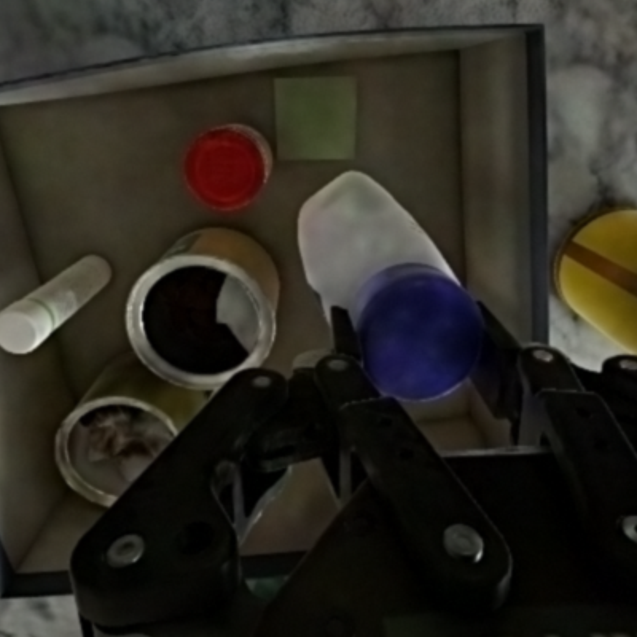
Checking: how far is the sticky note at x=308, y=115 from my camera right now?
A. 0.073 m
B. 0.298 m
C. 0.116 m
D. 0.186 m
B. 0.298 m
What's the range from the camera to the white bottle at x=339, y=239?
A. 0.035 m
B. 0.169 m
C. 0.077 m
B. 0.169 m
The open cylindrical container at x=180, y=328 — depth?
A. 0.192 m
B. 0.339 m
B. 0.339 m
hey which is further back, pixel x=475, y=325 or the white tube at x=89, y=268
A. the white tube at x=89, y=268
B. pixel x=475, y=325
A. the white tube at x=89, y=268
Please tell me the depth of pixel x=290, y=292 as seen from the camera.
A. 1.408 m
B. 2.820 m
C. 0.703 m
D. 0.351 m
D. 0.351 m
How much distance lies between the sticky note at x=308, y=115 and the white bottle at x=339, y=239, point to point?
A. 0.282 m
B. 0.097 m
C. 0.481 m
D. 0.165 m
D. 0.165 m
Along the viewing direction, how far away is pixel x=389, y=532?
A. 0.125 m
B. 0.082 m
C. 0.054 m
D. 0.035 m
B. 0.082 m
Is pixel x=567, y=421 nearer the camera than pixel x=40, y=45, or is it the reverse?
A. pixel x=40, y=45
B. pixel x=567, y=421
B. pixel x=567, y=421
